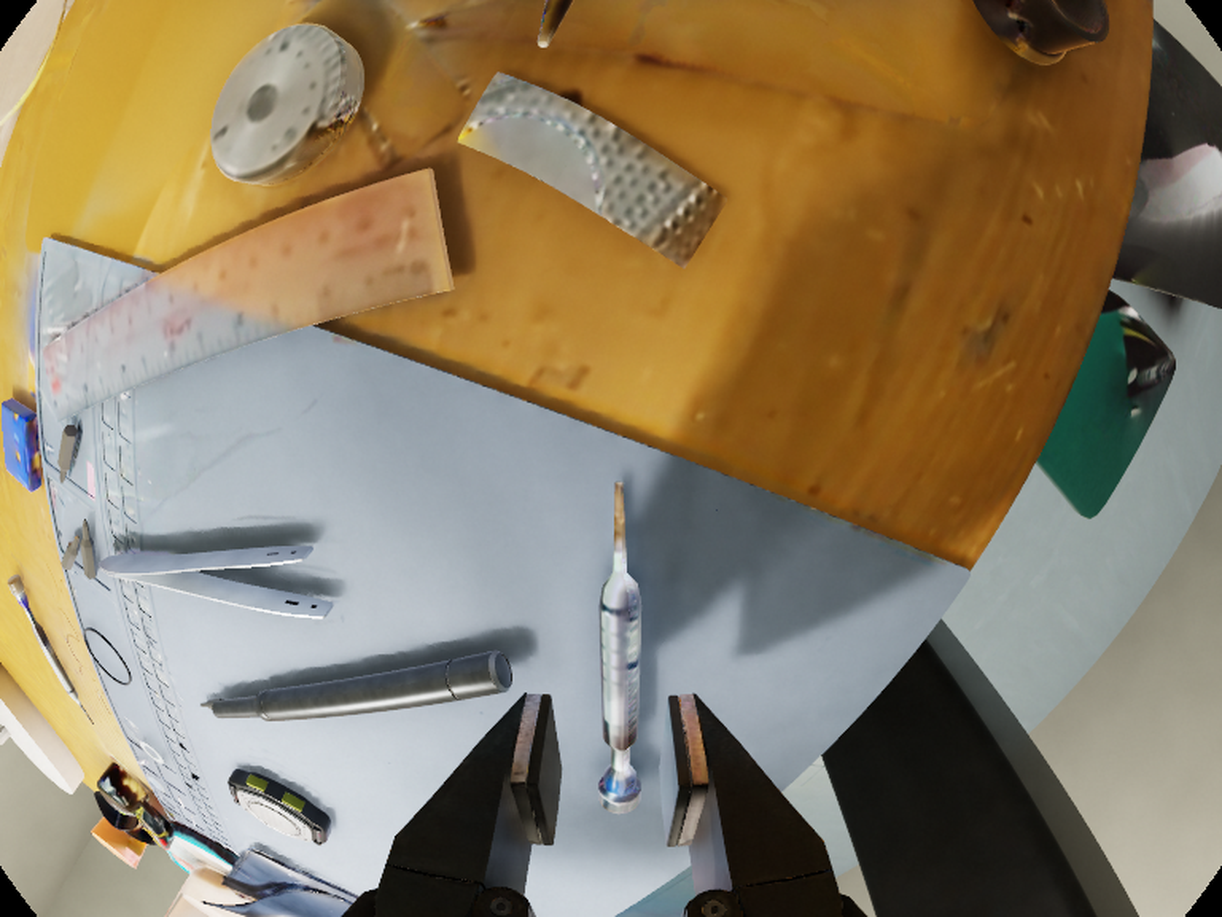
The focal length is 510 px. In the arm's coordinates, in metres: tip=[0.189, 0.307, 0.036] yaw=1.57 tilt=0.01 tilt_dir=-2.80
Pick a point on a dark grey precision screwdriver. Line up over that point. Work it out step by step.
Dark grey precision screwdriver: at (482, 683)
Going straight down, the gripper lands at: (610, 691)
Gap right in the picture ≈ -0.028 m
Gap up in the picture ≈ 0.004 m
Picture right, in the arm's axes = (cos(yaw), sin(yaw)) = (cos(1.57), sin(1.57)) = (0.001, 1.000)
Picture up, in the arm's axes = (-sin(yaw), cos(yaw)) = (-1.000, 0.001)
Move = gap right · picture right + gap up · picture up = -0.028 · (0.001, 1.000) + 0.004 · (-1.000, 0.001) = (-0.004, -0.028) m
New position = tip + move = (0.189, 0.307) + (-0.004, -0.028) = (0.185, 0.279) m
Distance to move = √((-0.004)² + (-0.028)²) = 0.028 m
Lined up before moving (within 0.02 m)? 0.028 ≥ 0.02, so no
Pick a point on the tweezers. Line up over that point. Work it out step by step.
Tweezers: at (207, 585)
Going straight down, the gripper lands at: (610, 691)
Gap right in the picture ≈ -0.108 m
Gap up in the picture ≈ 0.020 m
Picture right, in the arm's axes = (cos(yaw), sin(yaw)) = (cos(1.57), sin(1.57)) = (0.001, 1.000)
Picture up, in the arm's axes = (-sin(yaw), cos(yaw)) = (-1.000, 0.001)
Move = gap right · picture right + gap up · picture up = -0.108 · (0.001, 1.000) + 0.020 · (-1.000, 0.001) = (-0.020, -0.108) m
New position = tip + move = (0.189, 0.307) + (-0.020, -0.108) = (0.169, 0.199) m
Distance to move = √((-0.020)² + (-0.108)²) = 0.110 m
Lined up before moving (within 0.02 m)? 0.110 ≥ 0.02, so no
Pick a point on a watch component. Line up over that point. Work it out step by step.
Watch component: at (269, 814)
Going straight down, the gripper lands at: (610, 691)
Gap right in the picture ≈ -0.142 m
Gap up in the picture ≈ -0.099 m
Picture right, in the arm's axes = (cos(yaw), sin(yaw)) = (cos(1.57), sin(1.57)) = (0.001, 1.000)
Picture up, in the arm's axes = (-sin(yaw), cos(yaw)) = (-1.000, 0.001)
Move = gap right · picture right + gap up · picture up = -0.142 · (0.001, 1.000) + (-0.099) · (-1.000, 0.001) = (0.099, -0.142) m
New position = tip + move = (0.189, 0.307) + (0.099, -0.142) = (0.288, 0.165) m
Distance to move = √(0.099² + (-0.142)²) = 0.173 m
Lined up before moving (within 0.02 m)? 0.173 ≥ 0.02, so no
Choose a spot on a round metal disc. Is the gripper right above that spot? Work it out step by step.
Round metal disc: at (314, 78)
Going straight down, the gripper lands at: (610, 691)
Gap right in the picture ≈ -0.053 m
Gap up in the picture ≈ 0.130 m
Picture right, in the arm's axes = (cos(yaw), sin(yaw)) = (cos(1.57), sin(1.57)) = (0.001, 1.000)
Picture up, in the arm's axes = (-sin(yaw), cos(yaw)) = (-1.000, 0.001)
Move = gap right · picture right + gap up · picture up = -0.053 · (0.001, 1.000) + 0.130 · (-1.000, 0.001) = (-0.130, -0.053) m
New position = tip + move = (0.189, 0.307) + (-0.130, -0.053) = (0.059, 0.254) m
Distance to move = √((-0.130)² + (-0.053)²) = 0.140 m
Lined up (within 0.02 m)? 0.140 ≥ 0.02, so no
